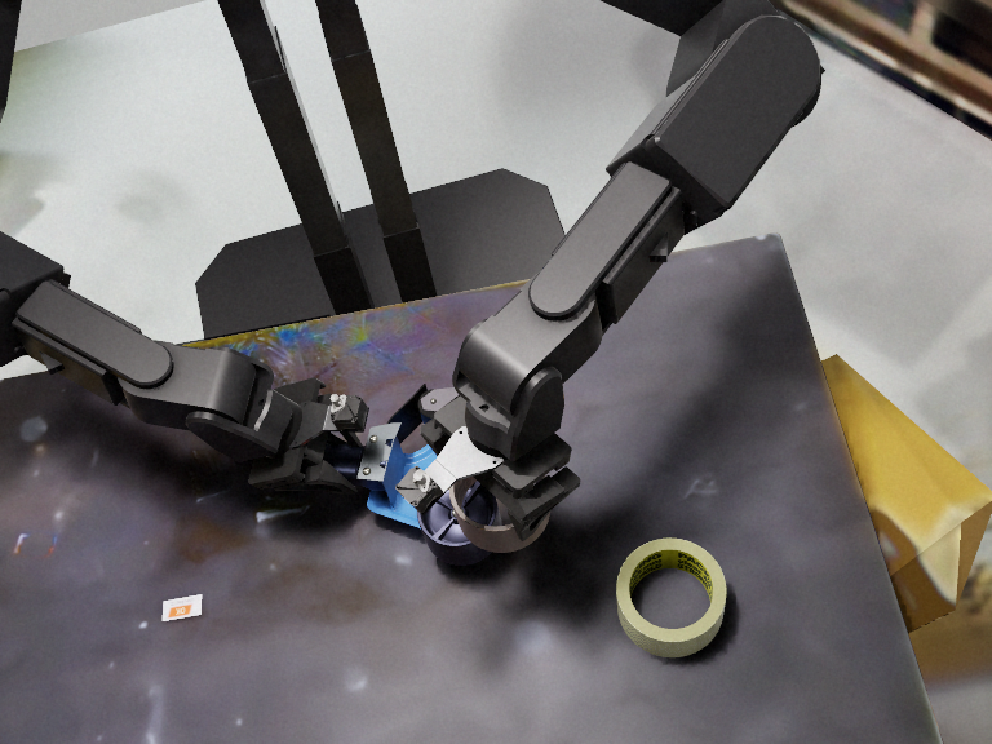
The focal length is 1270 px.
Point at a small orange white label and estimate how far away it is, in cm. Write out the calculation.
Pixel: (189, 603)
Edge pixels: (163, 611), (201, 604)
Apparent size = sqrt((201 - 163)^2 + (611 - 604)^2) = 39 px
True size ≈ 3.9 cm
Distance = focal length * true size / apparent size = 1270 * 3.9 / 39 = 127.0 cm
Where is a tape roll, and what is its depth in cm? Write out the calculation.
Pixel: (704, 630)
Edge pixels: (671, 538), (671, 657)
Apparent size = 657 - 538 = 119 px
True size ≈ 10.8 cm
Distance = focal length * true size / apparent size = 1270 * 10.8 / 119 = 115.3 cm
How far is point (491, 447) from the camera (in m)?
1.00
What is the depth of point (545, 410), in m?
0.98
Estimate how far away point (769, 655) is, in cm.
117.7
